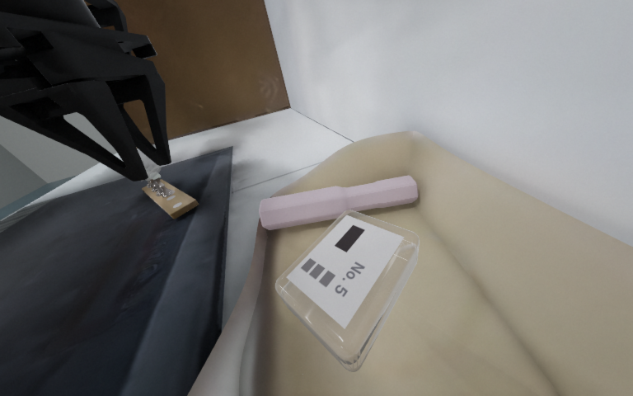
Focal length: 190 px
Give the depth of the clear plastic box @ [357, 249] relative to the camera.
80 mm
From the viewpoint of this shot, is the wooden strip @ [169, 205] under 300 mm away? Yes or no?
yes
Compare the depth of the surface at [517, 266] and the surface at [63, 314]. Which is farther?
the surface at [63, 314]
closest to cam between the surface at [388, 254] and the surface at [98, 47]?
the surface at [388, 254]
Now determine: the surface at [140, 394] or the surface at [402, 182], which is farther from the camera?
the surface at [402, 182]
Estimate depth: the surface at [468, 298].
78 mm
